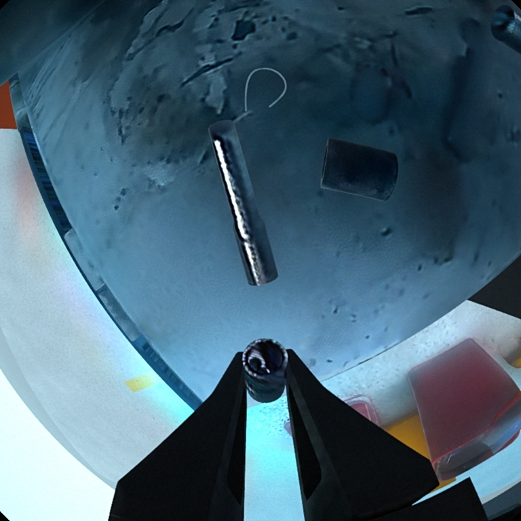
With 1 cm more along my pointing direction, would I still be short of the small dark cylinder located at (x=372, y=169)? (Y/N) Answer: Y
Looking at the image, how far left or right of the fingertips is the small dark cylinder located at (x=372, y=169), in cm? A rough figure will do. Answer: right: 4
